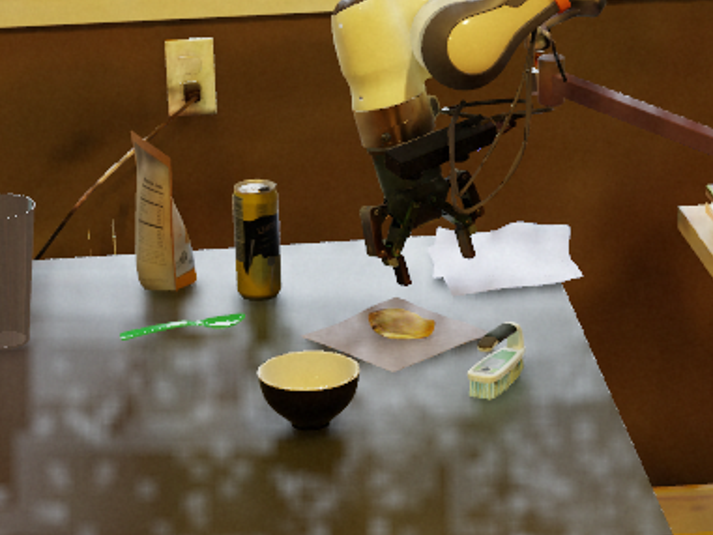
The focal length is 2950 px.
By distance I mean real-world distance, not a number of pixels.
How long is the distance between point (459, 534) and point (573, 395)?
0.39 meters

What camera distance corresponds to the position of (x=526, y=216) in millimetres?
4514

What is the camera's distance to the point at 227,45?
14.389ft

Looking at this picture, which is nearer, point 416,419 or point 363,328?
point 416,419

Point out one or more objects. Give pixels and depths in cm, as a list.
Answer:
- bowl [326,386]: 336.1 cm
- white scrub brush [508,360]: 341.8 cm
- yellow drink can [257,217]: 365.9 cm
- pouch [160,262]: 371.7 cm
- white paper sheet [504,266]: 376.9 cm

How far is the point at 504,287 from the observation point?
12.156ft

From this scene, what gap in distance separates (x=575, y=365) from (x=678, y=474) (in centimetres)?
125.6

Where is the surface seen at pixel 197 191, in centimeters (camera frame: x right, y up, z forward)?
(-24.0, 11.5, 446.1)

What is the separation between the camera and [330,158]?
4458 mm

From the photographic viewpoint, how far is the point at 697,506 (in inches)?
184.66

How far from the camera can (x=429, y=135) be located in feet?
11.07

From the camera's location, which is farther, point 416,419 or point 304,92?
point 304,92

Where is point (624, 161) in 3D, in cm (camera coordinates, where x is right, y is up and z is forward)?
(40.8, 16.1, 449.6)

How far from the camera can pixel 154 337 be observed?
3.60 meters

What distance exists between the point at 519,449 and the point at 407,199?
0.36 metres

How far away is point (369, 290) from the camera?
3727 mm

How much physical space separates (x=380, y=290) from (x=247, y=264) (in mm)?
175

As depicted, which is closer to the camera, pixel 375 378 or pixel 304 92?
pixel 375 378
